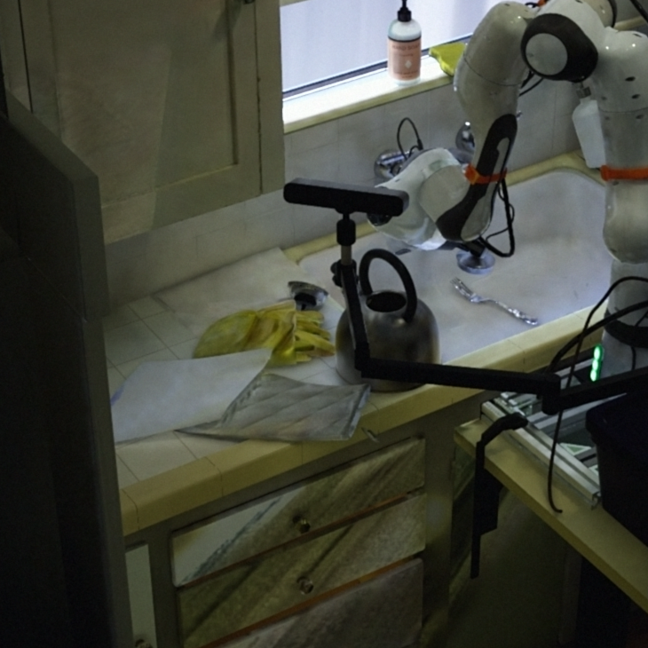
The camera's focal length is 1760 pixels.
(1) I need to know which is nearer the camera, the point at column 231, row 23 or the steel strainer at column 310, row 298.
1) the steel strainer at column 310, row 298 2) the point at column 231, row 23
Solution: 2)
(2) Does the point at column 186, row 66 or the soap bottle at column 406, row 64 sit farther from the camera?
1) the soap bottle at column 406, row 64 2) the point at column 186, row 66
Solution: 1)
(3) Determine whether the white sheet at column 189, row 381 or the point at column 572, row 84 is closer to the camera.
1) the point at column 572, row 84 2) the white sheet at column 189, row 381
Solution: 2)
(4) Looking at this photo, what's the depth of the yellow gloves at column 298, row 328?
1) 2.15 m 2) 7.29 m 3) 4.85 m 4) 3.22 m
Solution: 4)
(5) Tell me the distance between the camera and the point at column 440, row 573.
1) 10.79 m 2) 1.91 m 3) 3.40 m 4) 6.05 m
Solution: 3)
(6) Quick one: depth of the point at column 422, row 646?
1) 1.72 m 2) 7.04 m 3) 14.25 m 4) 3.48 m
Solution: 4)
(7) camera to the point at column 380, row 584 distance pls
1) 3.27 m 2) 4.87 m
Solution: 1)
